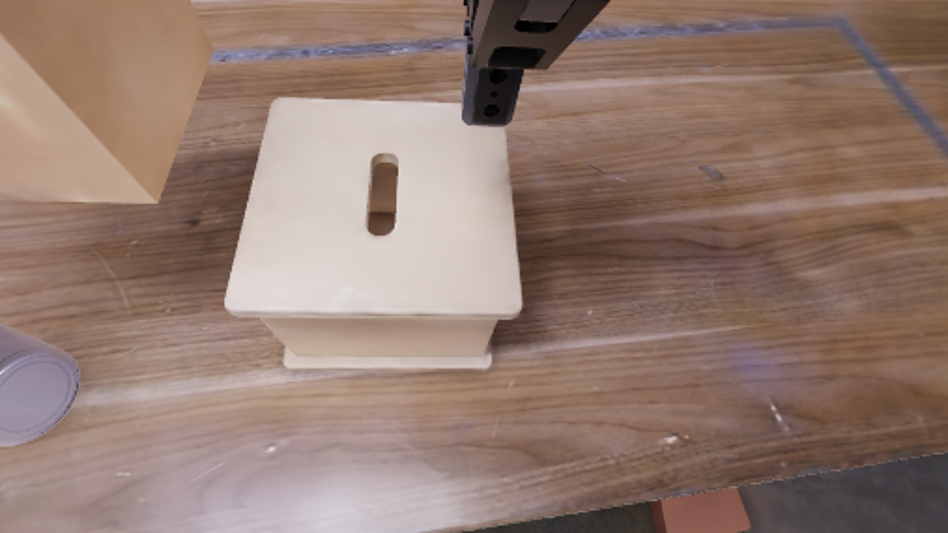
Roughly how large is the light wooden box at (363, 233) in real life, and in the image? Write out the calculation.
True size ≈ 14.9 cm
Endpoints: (241, 233), (516, 233)
Apparent size = 516 − 241 = 275 px
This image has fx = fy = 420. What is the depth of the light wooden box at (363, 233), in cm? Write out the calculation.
Depth = focal length × true size / apparent size = 420 × 14.9 / 275 = 22.8 cm
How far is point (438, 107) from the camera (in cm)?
27.5
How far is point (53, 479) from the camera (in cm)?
27.0
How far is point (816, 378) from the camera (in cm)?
32.4
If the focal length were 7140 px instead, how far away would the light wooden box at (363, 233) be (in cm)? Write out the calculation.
Depth = focal length × true size / apparent size = 7140 × 14.9 / 275 = 386.9 cm
